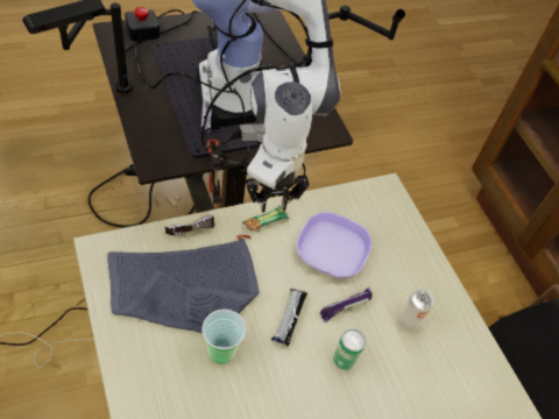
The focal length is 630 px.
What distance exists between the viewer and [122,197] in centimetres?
253.5

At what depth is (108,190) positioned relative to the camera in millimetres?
2549

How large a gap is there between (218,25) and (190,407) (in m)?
0.87

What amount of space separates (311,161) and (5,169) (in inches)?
49.74

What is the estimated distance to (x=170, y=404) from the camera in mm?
1333

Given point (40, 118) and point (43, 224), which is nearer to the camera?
point (43, 224)

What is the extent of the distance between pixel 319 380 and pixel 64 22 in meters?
0.96

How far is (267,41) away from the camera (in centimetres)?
197.0

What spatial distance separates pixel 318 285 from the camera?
5.103 feet

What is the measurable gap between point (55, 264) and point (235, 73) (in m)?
1.14

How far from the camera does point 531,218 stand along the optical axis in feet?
7.71

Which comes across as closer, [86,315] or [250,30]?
[250,30]

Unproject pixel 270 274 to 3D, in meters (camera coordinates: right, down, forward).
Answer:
(-0.022, 0.161, 1.559)

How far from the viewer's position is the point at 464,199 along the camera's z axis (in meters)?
2.74

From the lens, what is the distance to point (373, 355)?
1457 millimetres

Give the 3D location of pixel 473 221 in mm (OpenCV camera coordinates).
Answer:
(835, 53, 2668)

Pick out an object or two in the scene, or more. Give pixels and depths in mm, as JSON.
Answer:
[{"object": "green cup", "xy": [230, 336], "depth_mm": 1414}, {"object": "dark gray towel", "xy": [228, 270], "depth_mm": 1546}, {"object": "white drink can", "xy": [425, 303], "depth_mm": 1440}, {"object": "brown wrapped candy bar", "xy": [181, 229], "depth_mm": 1579}, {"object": "green soda can", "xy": [346, 357], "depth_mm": 1371}, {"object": "purple container", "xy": [339, 234], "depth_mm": 1654}]

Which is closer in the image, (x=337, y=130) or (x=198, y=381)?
(x=198, y=381)
